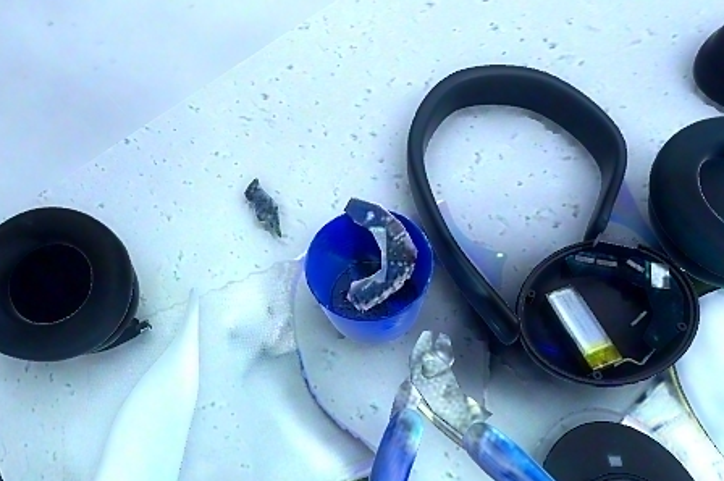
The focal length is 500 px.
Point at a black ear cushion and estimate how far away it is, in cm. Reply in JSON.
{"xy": [60, 262], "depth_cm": 29.6}
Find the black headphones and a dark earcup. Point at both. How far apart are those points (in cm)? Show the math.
Black headphones: at (642, 301), depth ≈ 26.8 cm
Dark earcup: at (713, 199), depth ≈ 26.3 cm
Difference across the image ≈ 6.4 cm
Depth difference = 26.8 - 26.3 = 0.5 cm
Distance = sqrt(difference across the image^2 + depth difference^2) = sqrt(6.4^2 + 0.5^2) = 6.4 cm
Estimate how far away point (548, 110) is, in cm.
33.0
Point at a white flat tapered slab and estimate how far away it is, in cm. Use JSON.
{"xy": [155, 439], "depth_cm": 27.0}
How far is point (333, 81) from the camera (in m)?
0.386
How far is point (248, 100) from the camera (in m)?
0.389
